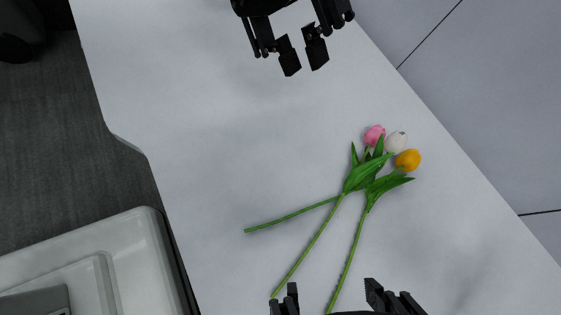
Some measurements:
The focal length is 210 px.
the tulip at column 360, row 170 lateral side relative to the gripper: Right
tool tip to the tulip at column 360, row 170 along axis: 5 inches
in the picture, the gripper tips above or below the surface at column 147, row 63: Below
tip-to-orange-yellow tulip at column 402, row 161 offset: Right by 7 inches; up by 5 inches; forward by 7 inches
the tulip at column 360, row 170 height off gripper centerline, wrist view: Up by 4 inches
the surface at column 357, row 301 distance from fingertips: 6 inches
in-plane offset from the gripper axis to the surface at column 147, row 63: Left by 10 inches; up by 12 inches
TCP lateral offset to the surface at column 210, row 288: Left by 5 inches
